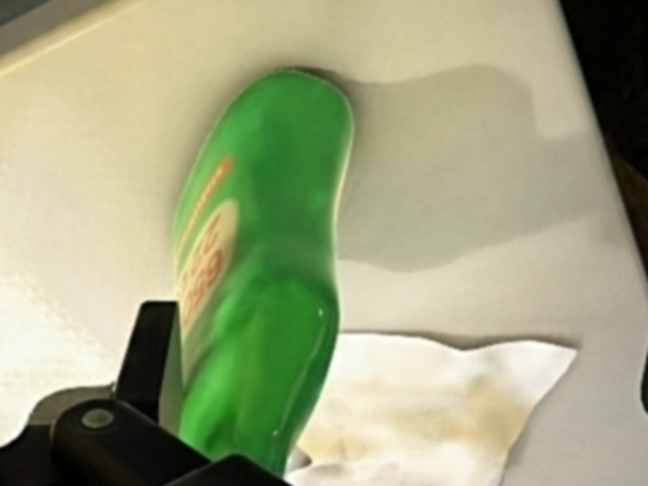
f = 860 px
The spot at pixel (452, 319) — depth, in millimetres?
The distance between the lens and the spot at pixel (452, 319) is 440 mm.
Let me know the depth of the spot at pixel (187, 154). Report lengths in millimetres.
The camera's distance to the spot at pixel (187, 154) comes out to 367 mm.
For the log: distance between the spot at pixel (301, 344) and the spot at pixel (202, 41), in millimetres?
In the real scene, the spot at pixel (301, 344) and the spot at pixel (202, 41) are separated by 134 mm, point to point.
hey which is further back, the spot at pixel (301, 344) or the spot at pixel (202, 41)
Between the spot at pixel (301, 344) and the spot at pixel (202, 41), the more distant from the lens is the spot at pixel (202, 41).
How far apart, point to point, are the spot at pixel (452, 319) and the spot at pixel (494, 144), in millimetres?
The real-world distance between the spot at pixel (452, 319) and the spot at pixel (494, 144) is approximately 110 mm.
